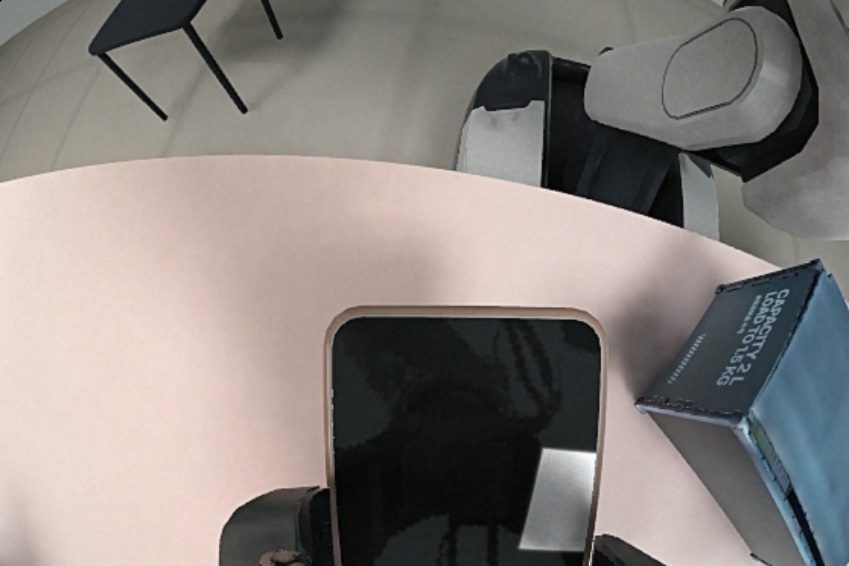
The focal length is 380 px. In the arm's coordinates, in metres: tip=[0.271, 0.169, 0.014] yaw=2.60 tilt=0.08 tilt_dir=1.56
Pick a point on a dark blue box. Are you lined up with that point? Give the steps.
Dark blue box: pixel (799, 388)
Going straight down, the gripper lands at: (445, 475)
Error right in the image ≈ 0.161 m
Error up in the image ≈ 0.049 m
Image right, in the arm's axes = (cos(yaw), sin(yaw)) = (cos(2.60), sin(2.60)) = (-0.857, 0.516)
Image up, in the arm's axes = (-sin(yaw), cos(yaw)) = (-0.516, -0.857)
Move = error right × image right + error up × image up = 0.161 × (-0.857, 0.516) + 0.049 × (-0.516, -0.857) = (-0.163, 0.041) m
Goal = tip + move = (0.271, 0.169) + (-0.163, 0.041) = (0.108, 0.210) m
Length of the move = √((-0.163)² + 0.041²) = 0.168 m
Lined up (within 0.02 m)? 0.168 ≥ 0.02, so no
